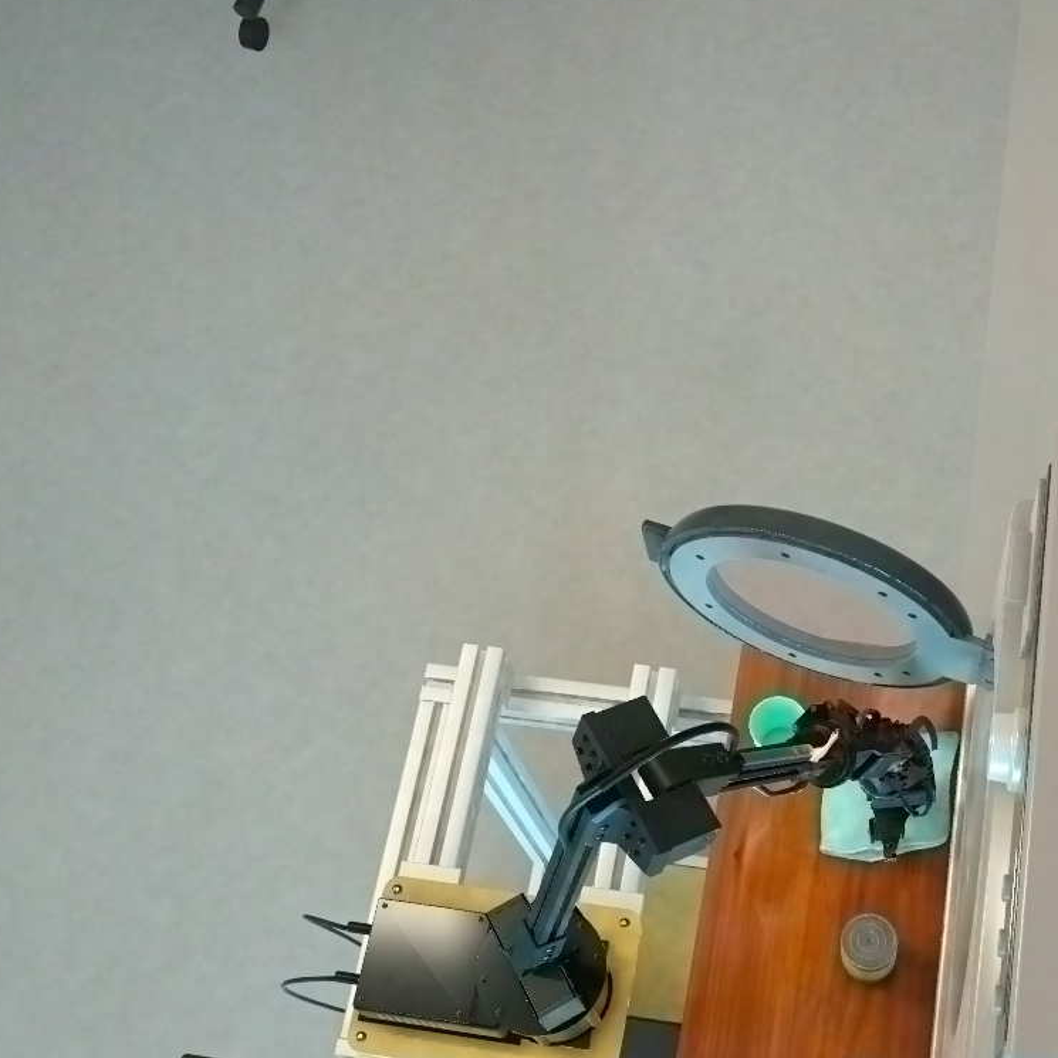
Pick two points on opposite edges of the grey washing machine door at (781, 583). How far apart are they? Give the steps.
Physical size ≈ 27.3 cm
Edge pixels: (643, 537), (982, 650)
Size in the image = √((982 - 643)² + (650 - 537)²) = 357 px
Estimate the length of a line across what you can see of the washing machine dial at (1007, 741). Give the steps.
Physical size ≈ 4.0 cm
Edge pixels: (1003, 782), (1010, 714)
Size in the image = √((1010 - 1003)² + (782 - 714)²) = 68 px
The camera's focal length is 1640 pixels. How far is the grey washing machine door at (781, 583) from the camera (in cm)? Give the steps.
Depth = focal length · physical size / size in the image = 1640 · 27.3 / 357 = 125.4 cm
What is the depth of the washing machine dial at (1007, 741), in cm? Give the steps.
Depth = focal length · physical size / size in the image = 1640 · 4.0 / 68 = 96.5 cm
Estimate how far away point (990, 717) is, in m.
1.27
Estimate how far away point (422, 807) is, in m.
1.46
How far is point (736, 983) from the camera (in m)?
1.35
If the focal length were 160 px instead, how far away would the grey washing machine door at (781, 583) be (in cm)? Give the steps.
Depth = focal length · physical size / size in the image = 160 · 27.3 / 357 = 12.2 cm
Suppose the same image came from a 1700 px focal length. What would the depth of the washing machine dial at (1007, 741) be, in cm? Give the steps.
Depth = focal length · physical size / size in the image = 1700 · 4.0 / 68 = 100.0 cm
